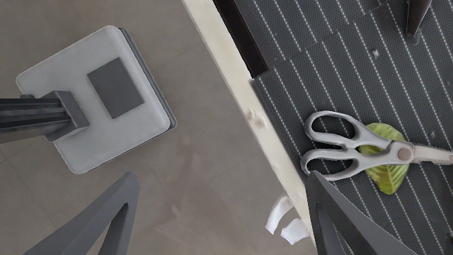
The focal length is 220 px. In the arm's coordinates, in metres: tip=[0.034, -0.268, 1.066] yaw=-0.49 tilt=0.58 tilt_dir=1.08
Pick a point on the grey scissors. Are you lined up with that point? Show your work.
Grey scissors: pixel (390, 151)
Going straight down, the gripper lands at: (225, 106)
Error right in the picture ≈ 0.184 m
Error up in the picture ≈ -0.016 m
Picture right, in the arm's axes = (cos(yaw), sin(yaw)) = (cos(-0.49), sin(-0.49)) = (0.882, -0.471)
Picture up, in the arm's axes = (-sin(yaw), cos(yaw)) = (0.471, 0.882)
Move = error right × picture right + error up × picture up = 0.184 × (0.882, -0.471) + (-0.016) × (0.471, 0.882) = (0.155, -0.101) m
Target = tip + move = (0.034, -0.268) + (0.155, -0.101) = (0.189, -0.369) m
Length of the move = √(0.155² + (-0.101)²) = 0.185 m
Lined up (within 0.02 m)? 0.185 ≥ 0.02, so no
